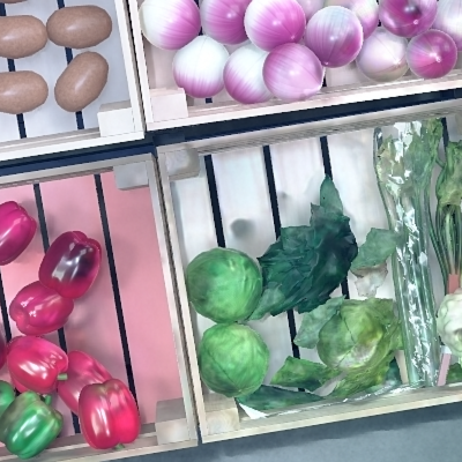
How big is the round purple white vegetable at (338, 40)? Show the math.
Actual size ≈ 6.8 cm
Edges: (315, 12), (353, 58)
Size in pixels = √((353 - 315)² + (58 - 12)²) = 60 px
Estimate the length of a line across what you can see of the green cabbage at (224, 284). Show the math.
Actual size ≈ 9.3 cm
Edges: (224, 248), (224, 323)
Size in pixels = 323 - 248 = 75 px
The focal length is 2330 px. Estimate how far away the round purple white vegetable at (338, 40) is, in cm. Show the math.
Distance = focal length · actual size / size in pixels = 2330 · 6.8 / 60 = 264.1 cm
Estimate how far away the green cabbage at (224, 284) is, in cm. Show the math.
Distance = focal length · actual size / size in pixels = 2330 · 9.3 / 75 = 288.9 cm
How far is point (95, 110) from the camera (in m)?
2.759
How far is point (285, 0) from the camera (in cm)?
264.3
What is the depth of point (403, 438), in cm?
336.4
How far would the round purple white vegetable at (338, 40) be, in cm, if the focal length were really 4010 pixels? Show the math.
Distance = focal length · actual size / size in pixels = 4010 · 6.8 / 60 = 454.5 cm
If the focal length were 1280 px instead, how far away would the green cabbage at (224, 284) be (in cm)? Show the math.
Distance = focal length · actual size / size in pixels = 1280 · 9.3 / 75 = 158.7 cm
